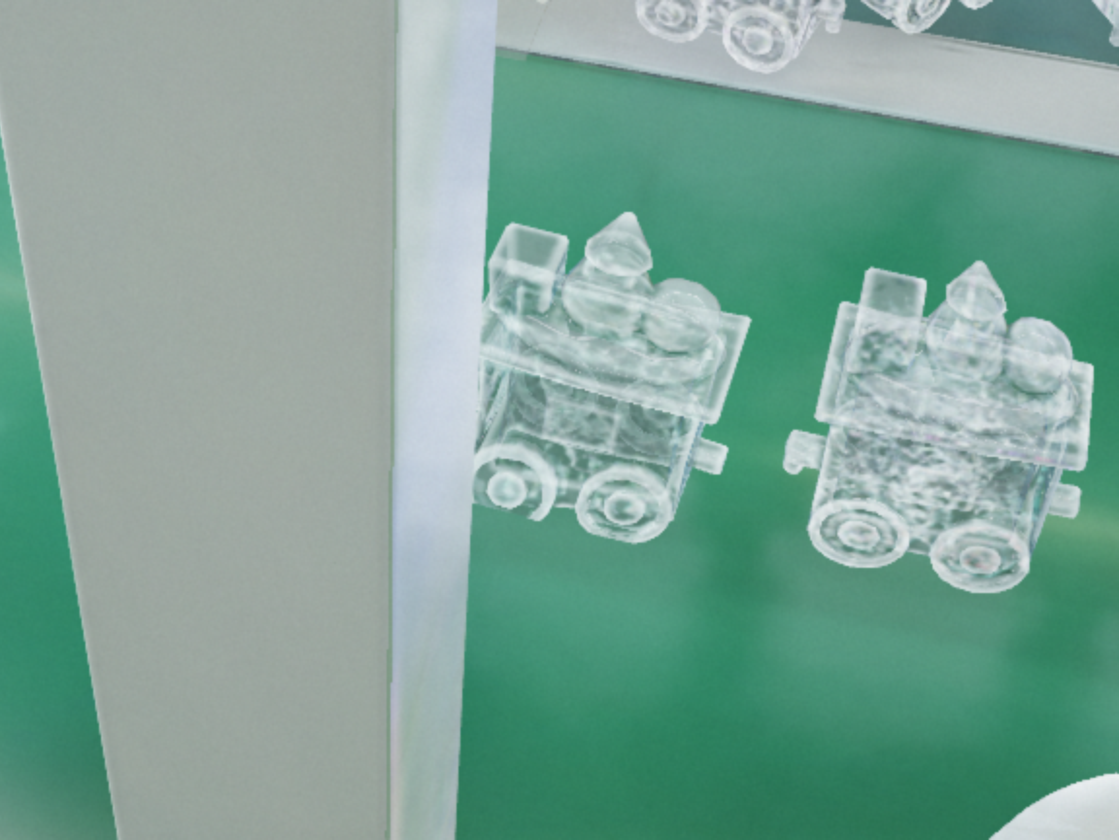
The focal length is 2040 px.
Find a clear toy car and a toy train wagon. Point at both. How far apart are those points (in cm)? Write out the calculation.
Clear toy car: at (972, 409), depth: about 42.5 cm
Toy train wagon: at (556, 422), depth: about 45.4 cm
Offset across the image: about 8.4 cm
Depth offset = 45.4 - 42.5 = 2.9 cm
Straight-line distance = sqrt(offset across the image^2 + depth offset^2) = sqrt(8.4^2 + 2.9^2) = 8.9 cm
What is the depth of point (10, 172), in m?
0.20
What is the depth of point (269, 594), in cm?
23.8
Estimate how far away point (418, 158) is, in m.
0.20
